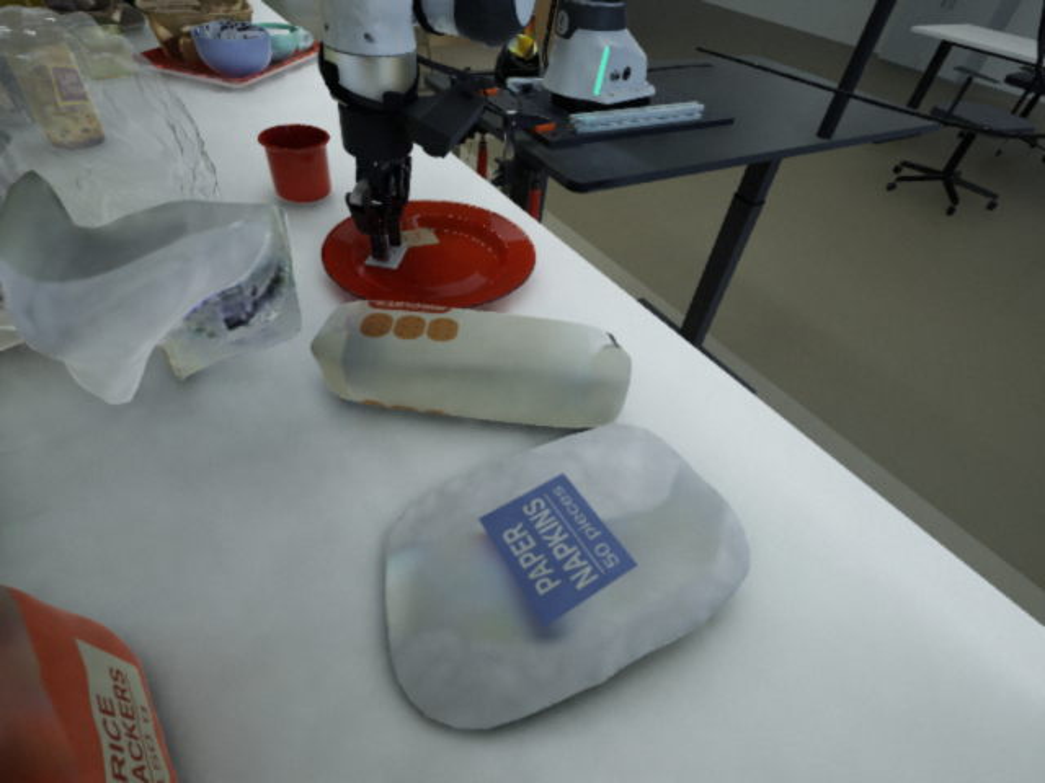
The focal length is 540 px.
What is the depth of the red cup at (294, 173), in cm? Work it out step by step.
Physical span ≈ 11.3 cm
Edge pixels: (293, 124), (296, 202)
Apparent span = √((296 - 293)² + (202 - 124)²) = 78 px
Depth = focal length × physical span / apparent span = 540 × 11.3 / 78 = 78.2 cm
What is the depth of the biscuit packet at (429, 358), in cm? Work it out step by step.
Physical span ≈ 27.1 cm
Edge pixels: (310, 344), (629, 382)
Apparent span = √((629 - 310)² + (382 - 344)²) = 321 px
Depth = focal length × physical span / apparent span = 540 × 27.1 / 321 = 45.6 cm
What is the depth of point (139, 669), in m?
0.31
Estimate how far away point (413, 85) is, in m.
0.54
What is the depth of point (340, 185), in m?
0.82
